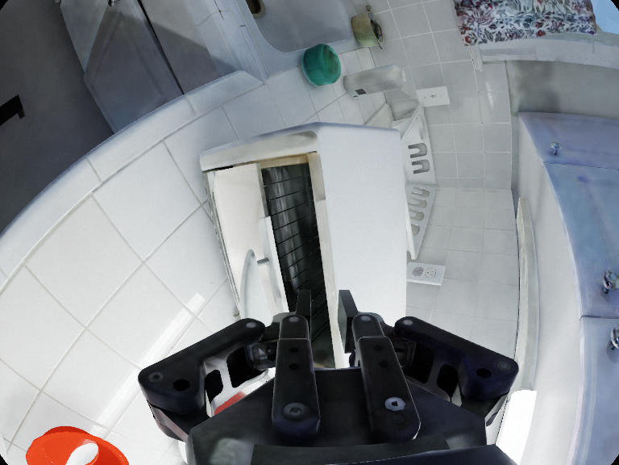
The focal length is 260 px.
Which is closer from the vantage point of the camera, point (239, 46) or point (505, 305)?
point (239, 46)

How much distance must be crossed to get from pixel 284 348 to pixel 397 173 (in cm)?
32.2

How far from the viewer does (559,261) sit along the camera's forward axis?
29.2 centimetres

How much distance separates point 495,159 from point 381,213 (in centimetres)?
79.0

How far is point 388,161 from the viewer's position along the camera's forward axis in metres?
0.317

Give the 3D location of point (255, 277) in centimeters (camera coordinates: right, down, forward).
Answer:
(-3.9, 3.2, 18.5)

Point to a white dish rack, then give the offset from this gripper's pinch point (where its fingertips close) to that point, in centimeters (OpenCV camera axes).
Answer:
(415, 130), offset (34.2, -38.2, 62.0)

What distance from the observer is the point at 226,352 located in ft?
0.290

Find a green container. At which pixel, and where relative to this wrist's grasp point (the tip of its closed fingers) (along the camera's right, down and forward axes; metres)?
(319,74), offset (0.011, -0.364, 0.310)

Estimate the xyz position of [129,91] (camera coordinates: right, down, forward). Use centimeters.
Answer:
(-52.2, -40.7, 55.7)

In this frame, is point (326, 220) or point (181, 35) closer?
point (326, 220)

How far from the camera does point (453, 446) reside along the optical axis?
4.2 cm

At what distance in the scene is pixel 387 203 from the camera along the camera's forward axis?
12.63 inches

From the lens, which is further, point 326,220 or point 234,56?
point 234,56

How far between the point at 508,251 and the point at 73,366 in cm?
96.9

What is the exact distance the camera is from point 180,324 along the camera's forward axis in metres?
0.314

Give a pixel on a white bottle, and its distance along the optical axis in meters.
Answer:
(380,77), 0.558 meters

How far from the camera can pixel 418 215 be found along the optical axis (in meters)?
0.902

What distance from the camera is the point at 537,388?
254 millimetres
